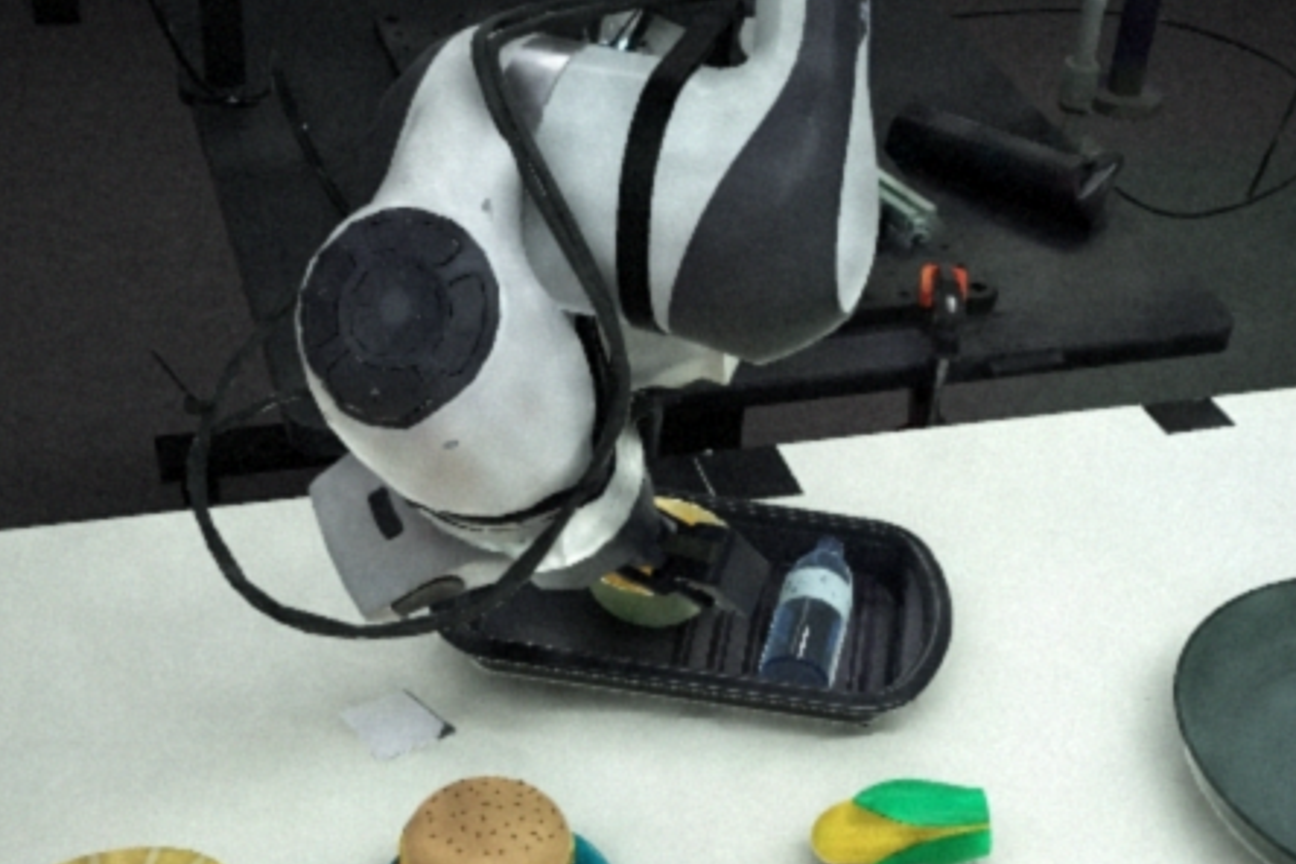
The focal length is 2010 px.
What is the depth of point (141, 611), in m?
0.979
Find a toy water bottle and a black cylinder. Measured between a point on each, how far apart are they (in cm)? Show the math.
Toy water bottle: pixel (818, 637), depth ≈ 96.9 cm
Black cylinder: pixel (920, 126), depth ≈ 139.7 cm
Offset across the image ≈ 33.9 cm
Depth offset = 139.7 − 96.9 = 42.8 cm
Distance = √(offset across the image² + depth offset²) = √(33.9² + 42.8²) = 54.6 cm
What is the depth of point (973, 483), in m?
1.157
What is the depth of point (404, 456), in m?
0.668
